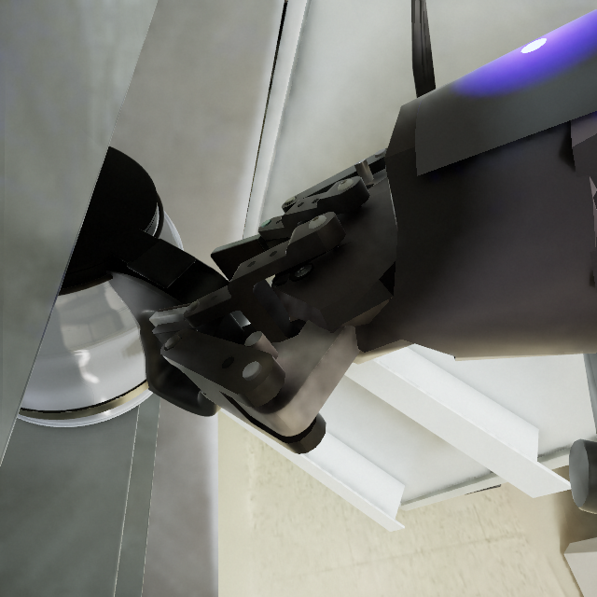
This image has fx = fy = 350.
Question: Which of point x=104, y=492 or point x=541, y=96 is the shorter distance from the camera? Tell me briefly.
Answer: Point x=541, y=96 sits closer.

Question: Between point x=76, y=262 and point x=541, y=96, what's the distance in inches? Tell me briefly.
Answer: It's about 6.9 inches.

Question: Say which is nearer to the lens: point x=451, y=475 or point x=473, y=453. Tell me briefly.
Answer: Point x=473, y=453 sits closer.

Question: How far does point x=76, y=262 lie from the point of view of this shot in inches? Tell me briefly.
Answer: It's about 6.3 inches away.

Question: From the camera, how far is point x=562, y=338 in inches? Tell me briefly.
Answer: The depth is 2.9 inches.

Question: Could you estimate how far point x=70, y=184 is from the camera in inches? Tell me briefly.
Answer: About 3.5 inches.

